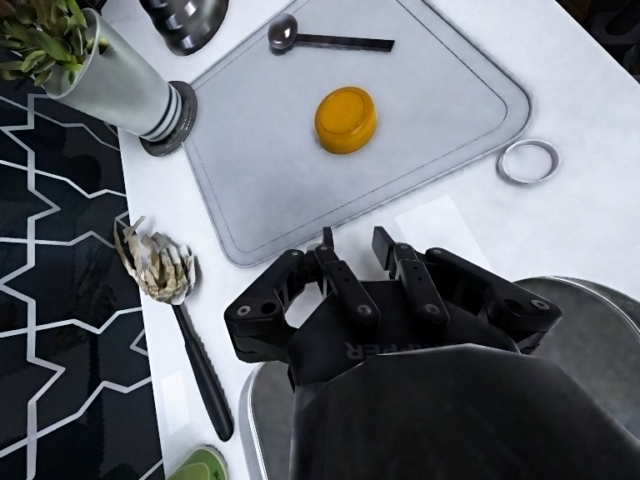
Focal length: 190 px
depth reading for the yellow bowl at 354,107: 0.21 m
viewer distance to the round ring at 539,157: 0.18 m
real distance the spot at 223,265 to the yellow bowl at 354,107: 0.27 m
